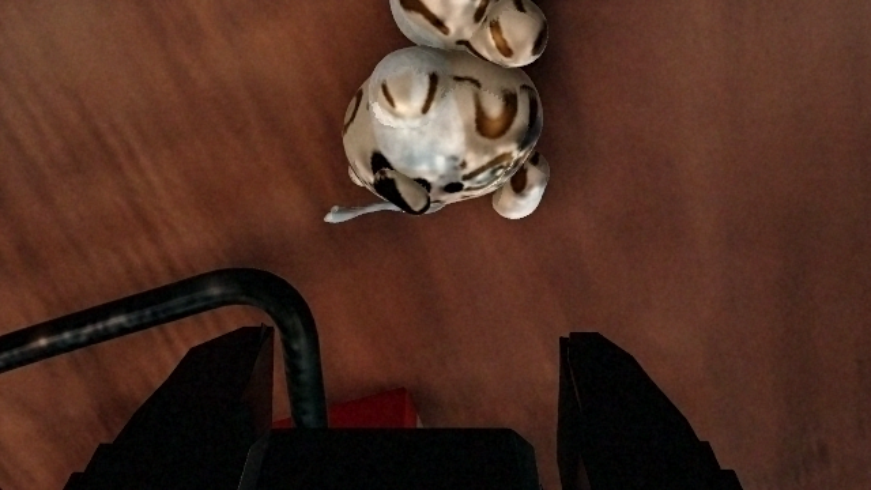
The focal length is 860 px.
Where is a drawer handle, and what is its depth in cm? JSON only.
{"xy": [202, 297], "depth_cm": 18.5}
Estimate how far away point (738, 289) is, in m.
0.23
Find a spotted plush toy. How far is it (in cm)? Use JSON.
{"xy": [445, 94], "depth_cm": 17.1}
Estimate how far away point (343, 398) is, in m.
0.24
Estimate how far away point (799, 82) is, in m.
0.20
